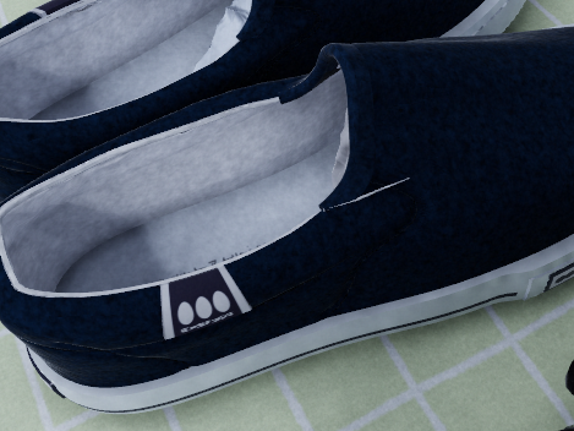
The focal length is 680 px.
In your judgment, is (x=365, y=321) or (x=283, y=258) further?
(x=365, y=321)

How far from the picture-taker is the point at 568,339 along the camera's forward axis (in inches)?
9.61

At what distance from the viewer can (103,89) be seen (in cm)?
29.2

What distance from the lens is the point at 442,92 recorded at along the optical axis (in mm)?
208

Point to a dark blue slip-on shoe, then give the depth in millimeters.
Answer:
(468, 192), 212 millimeters

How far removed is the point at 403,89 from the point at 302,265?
0.060m

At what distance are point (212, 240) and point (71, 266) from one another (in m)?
0.051

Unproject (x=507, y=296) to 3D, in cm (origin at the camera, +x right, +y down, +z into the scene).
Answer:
(8.0, 2.9, 24.5)

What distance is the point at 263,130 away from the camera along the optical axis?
245 mm

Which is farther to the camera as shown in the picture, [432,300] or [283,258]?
[432,300]

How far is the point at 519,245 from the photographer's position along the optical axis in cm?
22.7

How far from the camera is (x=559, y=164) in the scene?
22.0 centimetres

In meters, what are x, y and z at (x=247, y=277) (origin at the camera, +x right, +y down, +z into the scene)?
(-0.011, 0.018, 0.200)

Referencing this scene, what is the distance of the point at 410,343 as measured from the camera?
0.249 meters

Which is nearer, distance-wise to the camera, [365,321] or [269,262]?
[269,262]

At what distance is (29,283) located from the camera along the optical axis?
23.1 centimetres

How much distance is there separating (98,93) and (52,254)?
8.3 centimetres

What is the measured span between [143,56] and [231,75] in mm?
76
